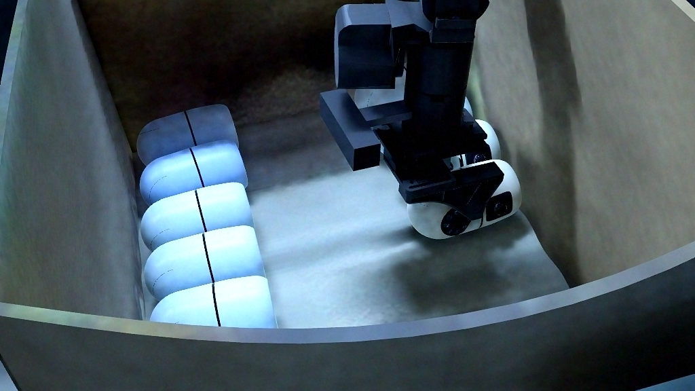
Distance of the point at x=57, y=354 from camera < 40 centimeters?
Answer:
yes
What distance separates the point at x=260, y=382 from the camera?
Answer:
approx. 31.6 centimeters
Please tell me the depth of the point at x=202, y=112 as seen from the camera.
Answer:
approx. 93.1 centimeters
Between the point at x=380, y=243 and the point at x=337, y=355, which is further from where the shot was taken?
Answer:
the point at x=380, y=243
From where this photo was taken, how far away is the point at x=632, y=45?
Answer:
approx. 51.6 centimeters
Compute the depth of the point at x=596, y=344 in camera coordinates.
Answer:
approx. 33.5 centimeters
